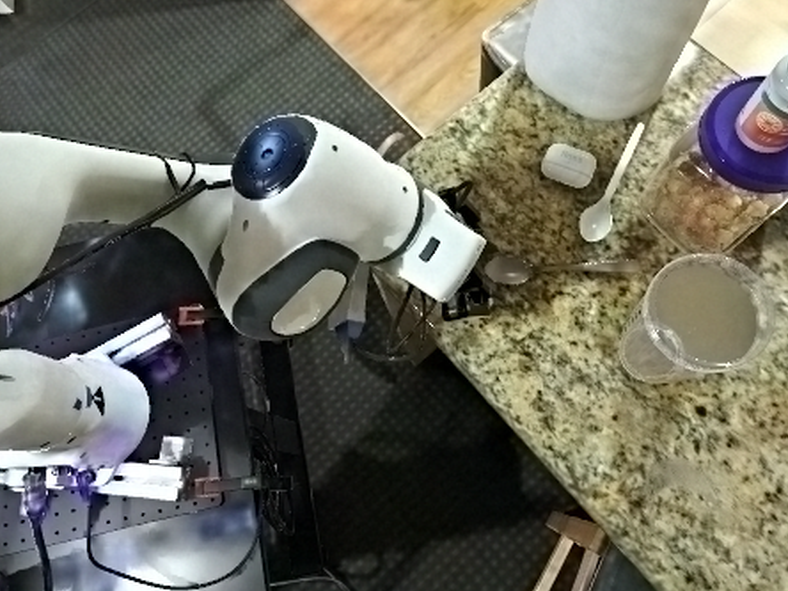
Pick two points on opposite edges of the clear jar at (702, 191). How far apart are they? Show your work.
Actual size ≈ 11.0 cm
Edges: (660, 164), (759, 227)
Size in the image = √((759 − 660)² + (227 − 164)²) = 117 px
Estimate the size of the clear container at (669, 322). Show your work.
Actual size ≈ 12.0 cm
Edges: (628, 318), (775, 318)
Size in the image = 775 − 628 = 147 px
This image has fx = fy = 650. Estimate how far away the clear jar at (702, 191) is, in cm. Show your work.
Distance from the camera = focal length × actual size / size in the image = 650 × 11.0 / 117 = 61.1 cm
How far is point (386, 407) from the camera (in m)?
1.679
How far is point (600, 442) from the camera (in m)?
0.684
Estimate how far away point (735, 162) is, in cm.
58.2
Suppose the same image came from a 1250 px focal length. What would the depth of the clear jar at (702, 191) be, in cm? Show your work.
Distance from the camera = focal length × actual size / size in the image = 1250 × 11.0 / 117 = 117.5 cm
